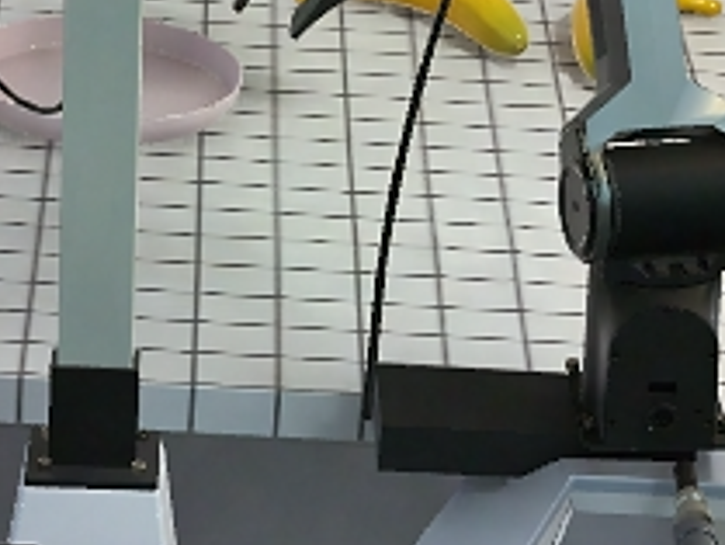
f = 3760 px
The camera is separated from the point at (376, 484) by 3.0 m.
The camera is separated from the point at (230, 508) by 3.0 m.
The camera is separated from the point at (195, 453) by 3.0 m.
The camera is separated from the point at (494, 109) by 2.5 m.
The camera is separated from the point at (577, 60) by 2.6 m.
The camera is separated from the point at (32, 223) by 2.3 m.
